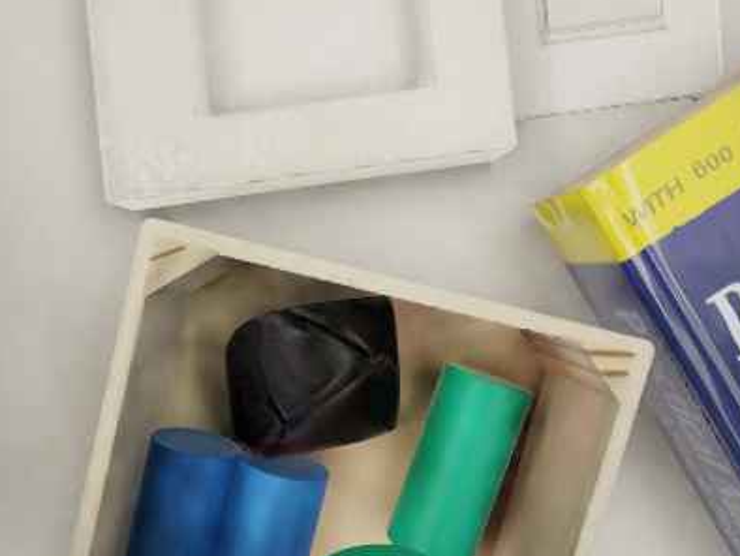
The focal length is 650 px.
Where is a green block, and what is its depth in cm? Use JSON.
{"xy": [487, 406], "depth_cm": 19.2}
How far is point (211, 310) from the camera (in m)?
0.216
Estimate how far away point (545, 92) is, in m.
0.214
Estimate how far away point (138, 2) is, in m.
0.183
